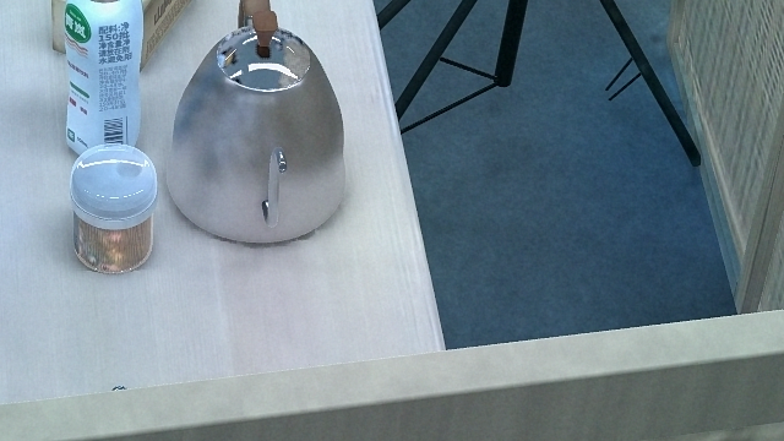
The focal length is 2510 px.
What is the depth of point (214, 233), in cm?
212.9
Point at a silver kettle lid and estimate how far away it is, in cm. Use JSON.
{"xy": [249, 52], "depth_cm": 205.8}
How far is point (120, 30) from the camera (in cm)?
207.1
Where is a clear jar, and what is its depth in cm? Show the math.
Position in the image: (131, 251)
Endpoints: (73, 241), (153, 243)
Size in the image = √((153 - 73)² + (243 - 241)²) = 80 px
True size ≈ 6.6 cm
Distance from the camera = focal length · true size / size in the image = 2510 · 6.6 / 80 = 207.1 cm
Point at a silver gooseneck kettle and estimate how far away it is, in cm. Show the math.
Position in the image: (244, 143)
Endpoints: (172, 135), (344, 145)
Size in the image = √((344 - 172)² + (145 - 135)²) = 172 px
True size ≈ 14.4 cm
Distance from the camera = focal length · true size / size in the image = 2510 · 14.4 / 172 = 210.1 cm
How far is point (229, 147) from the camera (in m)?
2.070
